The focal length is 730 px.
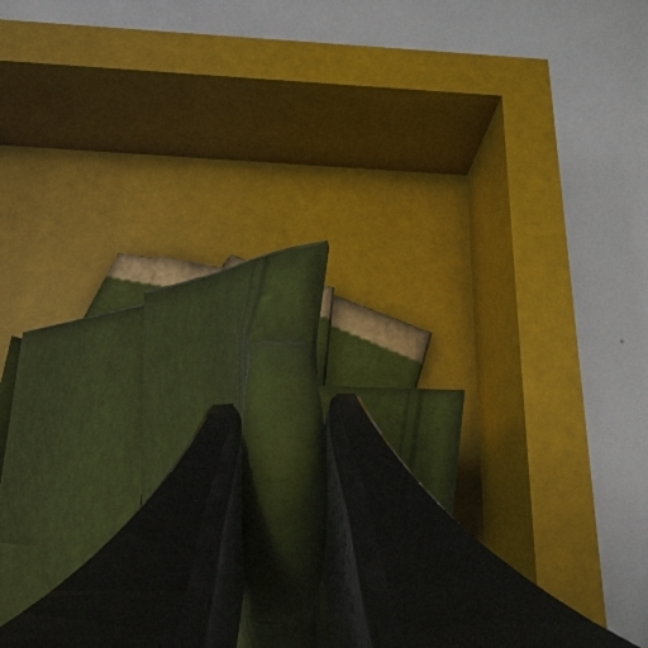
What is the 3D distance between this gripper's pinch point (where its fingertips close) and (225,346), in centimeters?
3.4

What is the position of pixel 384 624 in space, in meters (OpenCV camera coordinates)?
(0.005, 0.025, 0.062)

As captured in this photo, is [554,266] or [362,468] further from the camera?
[554,266]

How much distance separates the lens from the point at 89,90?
0.319m

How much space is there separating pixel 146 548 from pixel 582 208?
341mm

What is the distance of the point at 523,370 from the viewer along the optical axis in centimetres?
26.6

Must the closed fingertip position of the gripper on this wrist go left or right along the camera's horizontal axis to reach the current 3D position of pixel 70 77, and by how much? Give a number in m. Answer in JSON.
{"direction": "left", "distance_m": 0.101}

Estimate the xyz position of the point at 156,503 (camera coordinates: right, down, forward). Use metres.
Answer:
(-0.020, 0.022, 0.088)

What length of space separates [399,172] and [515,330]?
12.6cm

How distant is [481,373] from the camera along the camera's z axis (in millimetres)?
321

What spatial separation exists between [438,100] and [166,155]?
13.6 centimetres

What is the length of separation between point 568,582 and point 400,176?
20.8cm

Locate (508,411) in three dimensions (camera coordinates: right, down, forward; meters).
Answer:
(0.071, 0.034, 0.280)

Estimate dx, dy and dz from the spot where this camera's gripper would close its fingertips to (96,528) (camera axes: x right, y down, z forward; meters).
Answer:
(-0.053, 0.034, 0.072)

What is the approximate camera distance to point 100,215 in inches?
13.68

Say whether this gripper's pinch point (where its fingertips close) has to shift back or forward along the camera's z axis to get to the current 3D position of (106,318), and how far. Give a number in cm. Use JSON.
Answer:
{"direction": "forward", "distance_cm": 9.1}

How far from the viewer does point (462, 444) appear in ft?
1.040

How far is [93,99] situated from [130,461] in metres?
0.197

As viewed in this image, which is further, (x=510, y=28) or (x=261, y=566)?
(x=510, y=28)

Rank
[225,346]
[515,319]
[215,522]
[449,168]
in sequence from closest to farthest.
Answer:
[215,522] → [225,346] → [515,319] → [449,168]

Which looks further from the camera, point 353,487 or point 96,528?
point 96,528

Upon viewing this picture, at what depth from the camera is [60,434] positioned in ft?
0.711

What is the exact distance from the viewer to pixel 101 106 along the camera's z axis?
329 millimetres

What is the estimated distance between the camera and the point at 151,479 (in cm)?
18.0

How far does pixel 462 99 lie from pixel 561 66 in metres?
0.124

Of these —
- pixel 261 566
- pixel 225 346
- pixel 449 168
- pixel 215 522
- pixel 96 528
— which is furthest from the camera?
pixel 449 168

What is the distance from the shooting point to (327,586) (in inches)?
4.27
